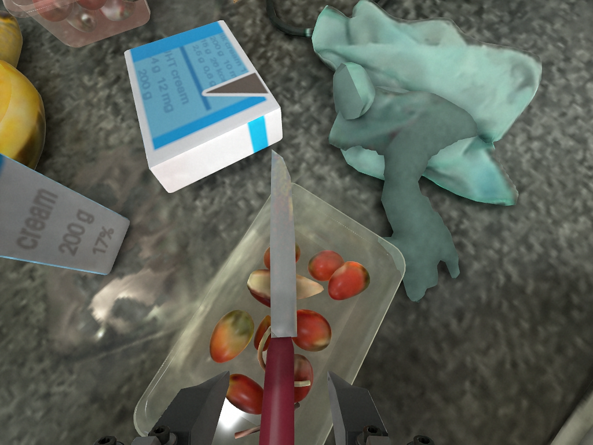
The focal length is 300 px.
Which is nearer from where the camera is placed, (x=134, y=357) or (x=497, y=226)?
(x=134, y=357)

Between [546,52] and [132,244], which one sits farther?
[546,52]

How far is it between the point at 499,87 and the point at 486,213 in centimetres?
8.3

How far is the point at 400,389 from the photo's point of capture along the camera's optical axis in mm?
179

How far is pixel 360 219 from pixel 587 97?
20.8 cm

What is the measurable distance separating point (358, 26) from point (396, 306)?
19.7cm

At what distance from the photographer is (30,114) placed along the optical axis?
199 millimetres

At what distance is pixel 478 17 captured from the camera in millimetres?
251

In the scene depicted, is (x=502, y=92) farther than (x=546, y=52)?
No

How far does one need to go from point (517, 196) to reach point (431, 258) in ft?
0.27

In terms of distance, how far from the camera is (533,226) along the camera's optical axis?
0.672 feet

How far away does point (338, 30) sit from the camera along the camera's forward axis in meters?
0.21

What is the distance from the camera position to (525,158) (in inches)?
8.58

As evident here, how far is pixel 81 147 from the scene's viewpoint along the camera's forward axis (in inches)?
8.68

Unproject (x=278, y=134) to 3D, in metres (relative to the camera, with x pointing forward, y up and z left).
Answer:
(0.184, 0.055, 0.011)

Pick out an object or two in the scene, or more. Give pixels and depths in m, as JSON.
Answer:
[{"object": "orange-red oval fruit", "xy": [224, 350], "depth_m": 0.166}, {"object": "red handled knife", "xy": [281, 346], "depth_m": 0.147}, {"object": "green cloth", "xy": [422, 68], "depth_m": 0.196}]

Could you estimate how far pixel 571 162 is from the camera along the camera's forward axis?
217 mm

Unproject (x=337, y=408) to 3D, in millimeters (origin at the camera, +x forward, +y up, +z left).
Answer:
(106, -67, -15)
